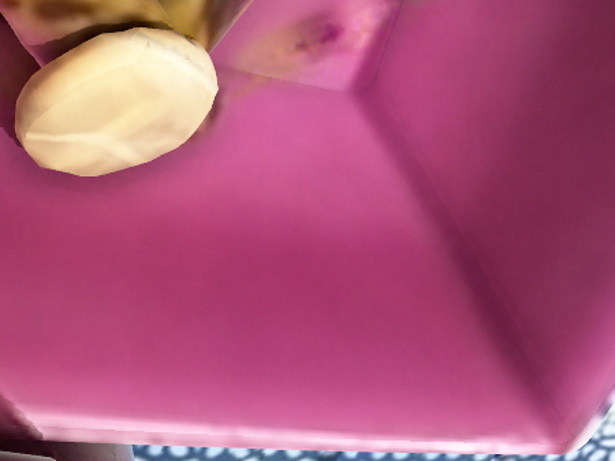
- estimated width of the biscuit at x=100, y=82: 0.042 metres
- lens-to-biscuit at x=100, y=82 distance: 0.182 metres
